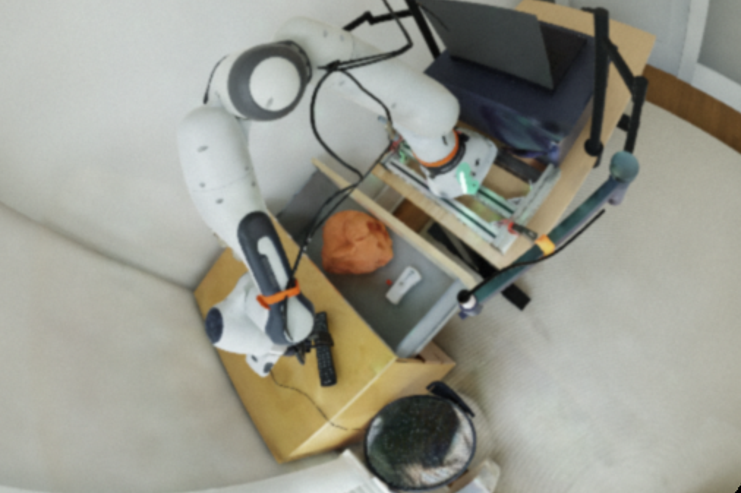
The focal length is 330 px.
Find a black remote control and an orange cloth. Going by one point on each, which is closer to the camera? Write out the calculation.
Black remote control: pixel (324, 375), depth ≈ 78.6 cm
Orange cloth: pixel (363, 249), depth ≈ 103.3 cm
Depths: 78.6 < 103.3
Closer: black remote control
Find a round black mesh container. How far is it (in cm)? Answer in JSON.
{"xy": [450, 414], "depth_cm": 89.1}
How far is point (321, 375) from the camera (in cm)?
78.8
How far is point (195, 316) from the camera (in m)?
1.169
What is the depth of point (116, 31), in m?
0.682
